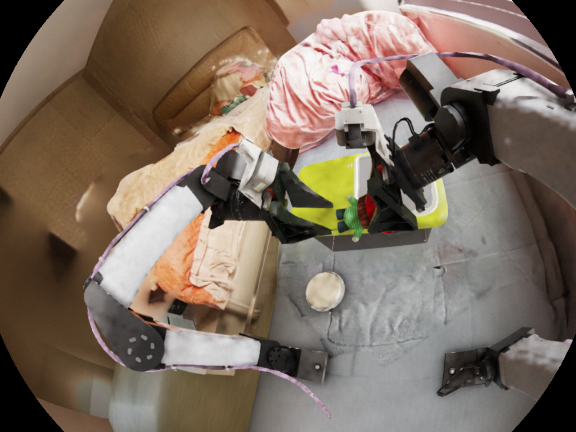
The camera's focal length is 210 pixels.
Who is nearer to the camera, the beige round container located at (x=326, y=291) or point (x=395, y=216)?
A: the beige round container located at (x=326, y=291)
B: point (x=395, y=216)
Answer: B: point (x=395, y=216)
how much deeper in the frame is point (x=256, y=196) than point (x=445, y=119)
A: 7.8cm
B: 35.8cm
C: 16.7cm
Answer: C: 16.7cm
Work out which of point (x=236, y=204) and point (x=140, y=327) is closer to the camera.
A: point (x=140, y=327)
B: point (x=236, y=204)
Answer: A: point (x=140, y=327)
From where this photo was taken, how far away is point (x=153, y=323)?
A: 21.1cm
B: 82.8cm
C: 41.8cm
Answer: A: 21.1cm
